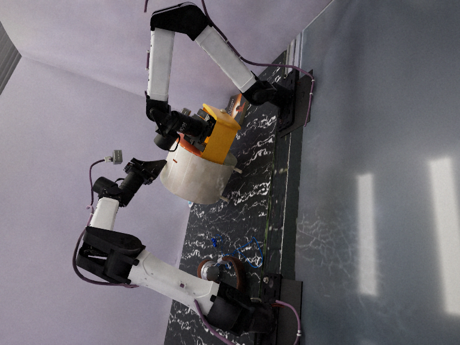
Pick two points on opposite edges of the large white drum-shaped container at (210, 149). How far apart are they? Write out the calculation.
True span ≈ 32.2 cm
Endpoints: (186, 200), (228, 115)
Apparent span = √((228 − 186)² + (200 − 115)²) = 95 px
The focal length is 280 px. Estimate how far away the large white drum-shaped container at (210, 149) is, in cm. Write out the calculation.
Depth = focal length × true span / apparent span = 280 × 32.2 / 95 = 94.9 cm
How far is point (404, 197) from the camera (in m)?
0.450
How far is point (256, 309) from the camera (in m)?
0.611
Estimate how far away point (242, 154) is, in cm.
104.5
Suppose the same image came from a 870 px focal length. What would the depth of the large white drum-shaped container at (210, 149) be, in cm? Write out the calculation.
Depth = focal length × true span / apparent span = 870 × 32.2 / 95 = 294.9 cm
